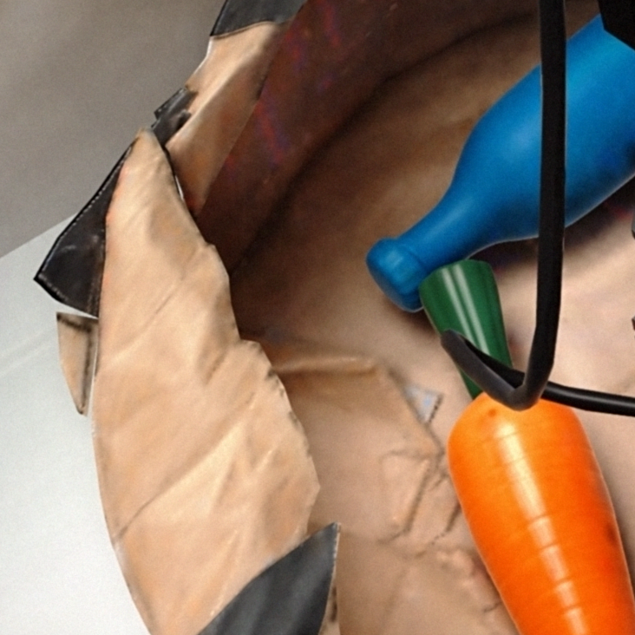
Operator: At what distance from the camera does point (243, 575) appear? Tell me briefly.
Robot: The camera depth at point (243, 575) is 385 mm.
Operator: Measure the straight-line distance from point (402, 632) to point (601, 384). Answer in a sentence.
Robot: In the real scene, point (402, 632) and point (601, 384) are separated by 71 mm, point to point.
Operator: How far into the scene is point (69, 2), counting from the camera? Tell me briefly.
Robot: Point (69, 2) appears at a camera distance of 480 mm.
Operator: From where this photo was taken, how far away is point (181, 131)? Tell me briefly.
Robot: Point (181, 131) is at a depth of 439 mm.
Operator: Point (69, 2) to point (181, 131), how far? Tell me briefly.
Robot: From point (69, 2) to point (181, 131) it is 58 mm.
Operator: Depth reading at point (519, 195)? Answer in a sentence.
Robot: The distance between the camera and point (519, 195) comes out to 478 mm.
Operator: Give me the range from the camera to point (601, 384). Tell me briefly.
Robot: Point (601, 384) appears at a camera distance of 478 mm.
